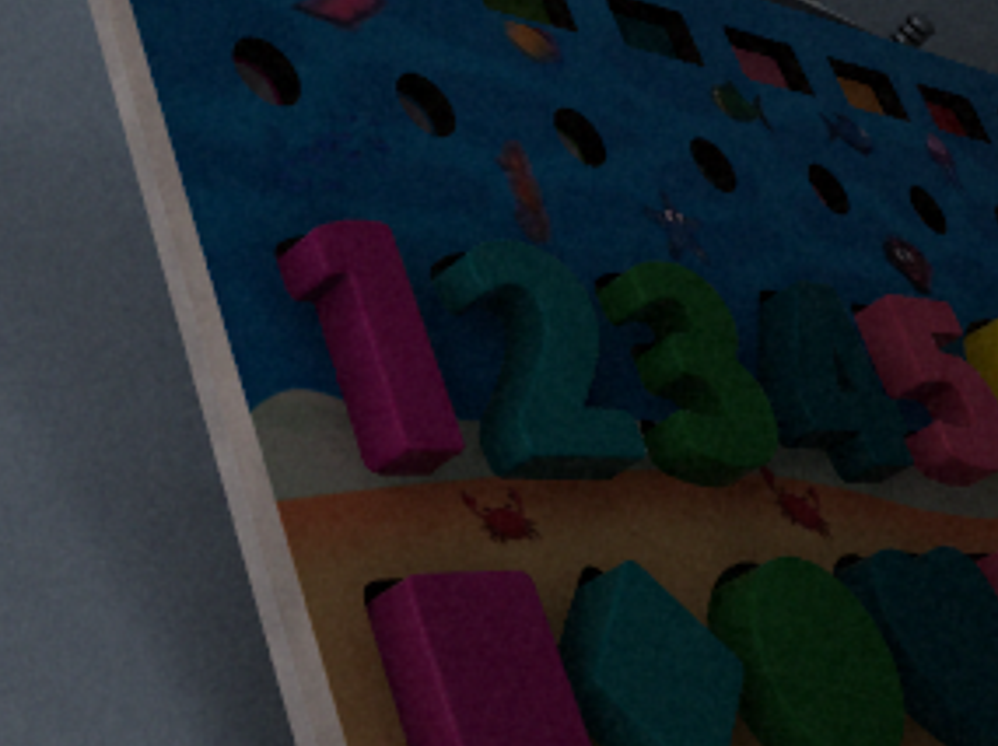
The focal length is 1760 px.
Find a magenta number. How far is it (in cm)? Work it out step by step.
Pixel: (397, 404)
Edges: (325, 224), (419, 475)
Apparent size = √((419 − 325)² + (475 − 224)²) = 268 px
Physical size ≈ 3.6 cm
Distance from the camera = focal length × physical size / apparent size = 1760 × 3.6 / 268 = 23.6 cm
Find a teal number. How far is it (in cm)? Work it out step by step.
Pixel: (803, 387)
Edges: (770, 298), (870, 482)
Apparent size = √((870 − 770)² + (482 − 298)²) = 209 px
Physical size ≈ 3.6 cm
Distance from the camera = focal length × physical size / apparent size = 1760 × 3.6 / 209 = 30.3 cm
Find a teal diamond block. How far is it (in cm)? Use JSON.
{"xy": [677, 681], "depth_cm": 23.3}
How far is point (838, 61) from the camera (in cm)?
39.0
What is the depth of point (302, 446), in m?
0.22
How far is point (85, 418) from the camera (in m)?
0.27
